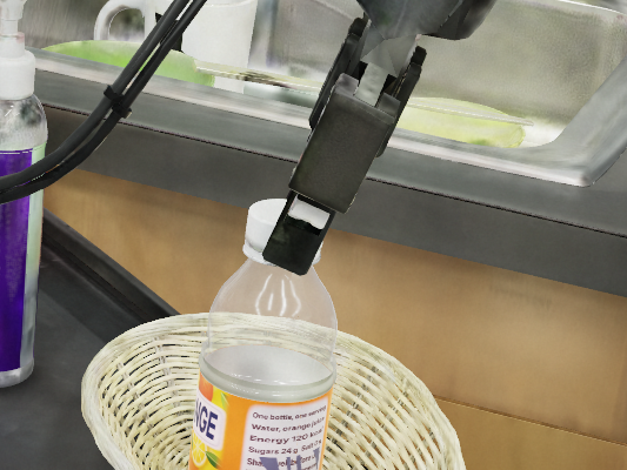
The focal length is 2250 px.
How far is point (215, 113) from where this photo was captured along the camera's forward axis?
1450mm

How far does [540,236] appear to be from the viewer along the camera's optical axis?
1.348 metres

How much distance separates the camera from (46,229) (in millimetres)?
1321

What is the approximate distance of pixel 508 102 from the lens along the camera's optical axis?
1.814 m

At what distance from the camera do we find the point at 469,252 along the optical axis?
53.83 inches

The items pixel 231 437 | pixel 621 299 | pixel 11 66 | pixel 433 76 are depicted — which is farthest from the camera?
pixel 433 76

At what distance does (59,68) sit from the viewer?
1.491 meters

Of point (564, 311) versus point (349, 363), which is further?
point (564, 311)

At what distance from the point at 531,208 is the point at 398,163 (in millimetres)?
96

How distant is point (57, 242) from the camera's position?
133.3 cm

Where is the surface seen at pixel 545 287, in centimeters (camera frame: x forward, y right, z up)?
(138.7, 14.3, -3.2)

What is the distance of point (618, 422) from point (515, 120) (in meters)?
0.386

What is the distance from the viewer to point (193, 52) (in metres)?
1.764

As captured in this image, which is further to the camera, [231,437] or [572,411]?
[572,411]

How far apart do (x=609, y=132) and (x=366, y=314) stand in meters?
0.206

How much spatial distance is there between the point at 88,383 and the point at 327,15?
32.86 inches

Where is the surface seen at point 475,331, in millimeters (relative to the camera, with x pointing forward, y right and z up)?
(1413, 102, -61)

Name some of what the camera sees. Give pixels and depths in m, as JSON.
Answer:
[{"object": "basket", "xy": [160, 333], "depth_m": 1.117}]
